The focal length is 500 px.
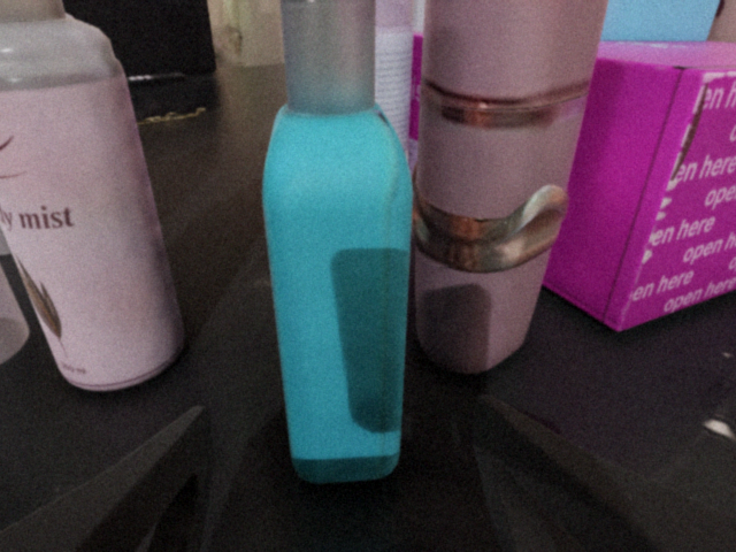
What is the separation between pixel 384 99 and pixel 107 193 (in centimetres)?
17.1

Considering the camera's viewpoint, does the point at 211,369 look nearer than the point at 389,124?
No

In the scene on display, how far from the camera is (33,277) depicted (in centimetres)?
16.7

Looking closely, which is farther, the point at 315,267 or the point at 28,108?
the point at 28,108

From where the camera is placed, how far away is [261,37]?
127.0 cm

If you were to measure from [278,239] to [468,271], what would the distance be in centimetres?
8.7

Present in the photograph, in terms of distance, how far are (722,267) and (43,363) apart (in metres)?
0.311

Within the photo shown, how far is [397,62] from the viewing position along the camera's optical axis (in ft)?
0.907

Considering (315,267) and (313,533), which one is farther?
(313,533)

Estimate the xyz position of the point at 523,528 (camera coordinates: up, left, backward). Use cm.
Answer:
(-4.9, -3.0, -9.8)

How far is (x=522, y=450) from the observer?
9.0 centimetres

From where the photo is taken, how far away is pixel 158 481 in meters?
0.080

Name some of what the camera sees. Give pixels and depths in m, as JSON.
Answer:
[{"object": "turquoise perfume bottle", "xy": [343, 407], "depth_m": 0.135}, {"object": "pink spray bottle", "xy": [82, 252], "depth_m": 0.163}]

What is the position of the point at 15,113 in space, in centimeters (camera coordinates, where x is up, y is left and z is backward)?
(4.7, 10.2, -13.8)

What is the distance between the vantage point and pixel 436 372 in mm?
209

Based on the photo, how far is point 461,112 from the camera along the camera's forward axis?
0.152m

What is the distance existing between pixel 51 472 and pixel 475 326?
158 millimetres

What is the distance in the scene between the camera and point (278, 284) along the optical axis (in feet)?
0.381
